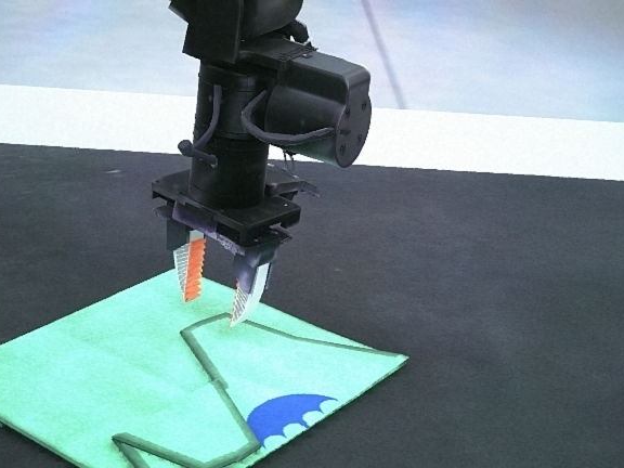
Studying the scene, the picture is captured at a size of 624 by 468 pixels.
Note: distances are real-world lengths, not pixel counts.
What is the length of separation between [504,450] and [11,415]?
0.341 m

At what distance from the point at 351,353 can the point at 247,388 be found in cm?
10.2

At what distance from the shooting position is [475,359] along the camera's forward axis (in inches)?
43.26

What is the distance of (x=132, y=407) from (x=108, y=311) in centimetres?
14.6

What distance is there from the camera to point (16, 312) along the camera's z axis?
1.107 m

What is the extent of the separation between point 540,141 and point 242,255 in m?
0.725

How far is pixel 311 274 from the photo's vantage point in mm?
1223

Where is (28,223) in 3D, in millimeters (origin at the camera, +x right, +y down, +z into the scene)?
(-259, -9, 1274)

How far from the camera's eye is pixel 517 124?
1732 mm

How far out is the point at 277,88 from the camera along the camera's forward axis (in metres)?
0.980

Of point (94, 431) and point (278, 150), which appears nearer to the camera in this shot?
point (94, 431)

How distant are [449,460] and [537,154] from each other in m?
0.739

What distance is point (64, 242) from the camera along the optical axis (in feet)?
4.077

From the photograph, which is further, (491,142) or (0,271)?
(491,142)

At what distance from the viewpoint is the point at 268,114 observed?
0.980 m

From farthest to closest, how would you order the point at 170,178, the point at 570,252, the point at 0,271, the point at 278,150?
the point at 278,150
the point at 570,252
the point at 0,271
the point at 170,178

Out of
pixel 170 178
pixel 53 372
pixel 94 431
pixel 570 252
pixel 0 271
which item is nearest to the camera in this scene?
pixel 94 431

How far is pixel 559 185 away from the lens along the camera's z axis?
149.5 centimetres

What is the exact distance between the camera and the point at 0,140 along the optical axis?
4.964ft

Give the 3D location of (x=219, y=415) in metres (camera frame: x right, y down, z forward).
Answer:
(-0.064, 0.125, 0.957)

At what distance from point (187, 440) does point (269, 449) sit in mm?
55

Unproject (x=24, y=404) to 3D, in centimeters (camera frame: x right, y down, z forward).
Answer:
(-19.7, 11.7, 95.7)

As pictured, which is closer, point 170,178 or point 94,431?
point 94,431
